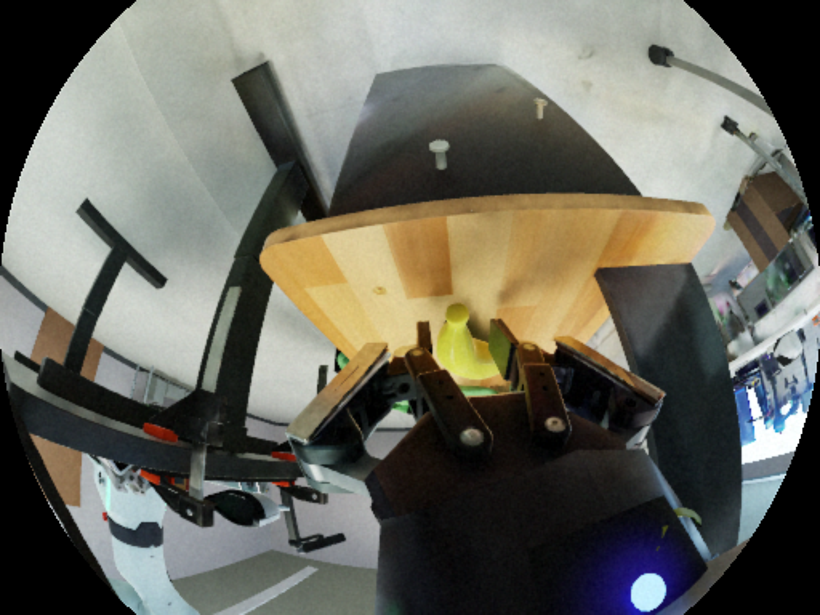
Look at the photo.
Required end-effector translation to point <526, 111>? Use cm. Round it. right: 11 centimeters, up: 21 centimeters, forward: 18 centimeters
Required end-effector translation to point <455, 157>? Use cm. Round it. right: 1 centimeter, up: 12 centimeters, forward: 10 centimeters
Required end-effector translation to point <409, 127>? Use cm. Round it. left: 3 centimeters, up: 17 centimeters, forward: 17 centimeters
